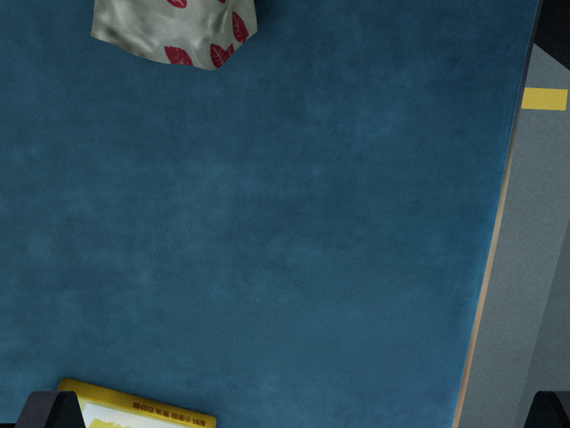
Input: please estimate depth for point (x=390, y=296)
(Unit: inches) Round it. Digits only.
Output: 19
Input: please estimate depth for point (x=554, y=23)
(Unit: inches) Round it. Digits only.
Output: 23
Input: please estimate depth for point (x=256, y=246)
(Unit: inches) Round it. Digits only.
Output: 18
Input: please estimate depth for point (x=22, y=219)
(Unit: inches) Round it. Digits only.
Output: 17
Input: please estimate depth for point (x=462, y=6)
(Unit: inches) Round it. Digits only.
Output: 14
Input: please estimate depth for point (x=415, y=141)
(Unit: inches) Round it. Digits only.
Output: 16
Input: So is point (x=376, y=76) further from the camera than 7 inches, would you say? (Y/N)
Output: Y
